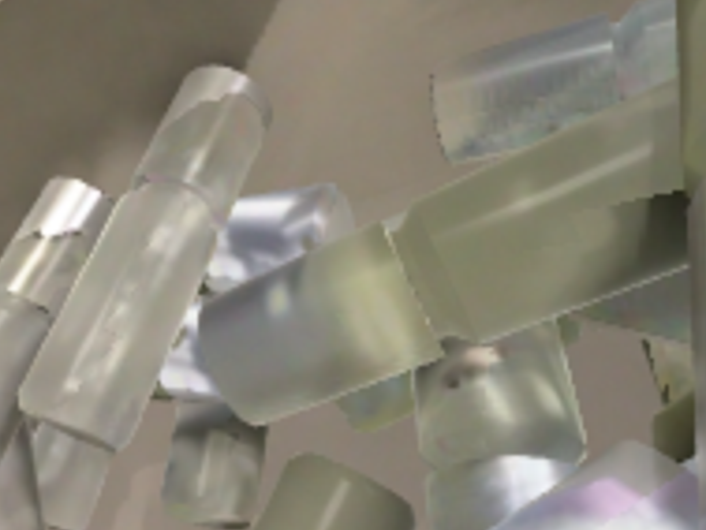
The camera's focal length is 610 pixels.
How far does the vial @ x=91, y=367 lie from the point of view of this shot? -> 3.3 in.
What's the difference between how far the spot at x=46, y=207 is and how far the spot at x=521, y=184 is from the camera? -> 1.3 in.
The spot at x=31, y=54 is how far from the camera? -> 4.7 in.
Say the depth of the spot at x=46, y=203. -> 4.3 in.
